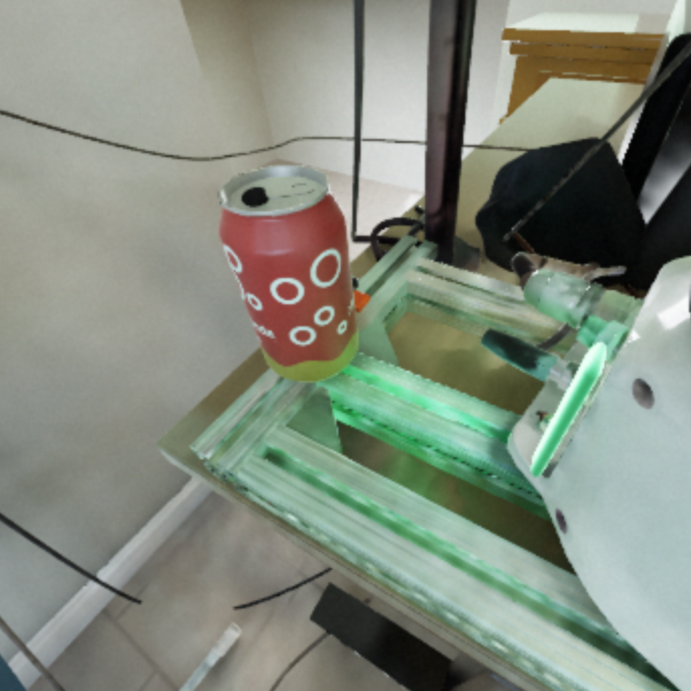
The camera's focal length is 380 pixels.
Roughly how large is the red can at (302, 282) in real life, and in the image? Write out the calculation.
Actual size ≈ 12.4 cm
Edge pixels: (259, 168), (337, 374)
Size in pixels = √((337 − 259)² + (374 − 168)²) = 220 px
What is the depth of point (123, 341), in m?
0.710
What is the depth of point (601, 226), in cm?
34.0
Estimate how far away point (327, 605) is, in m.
0.755
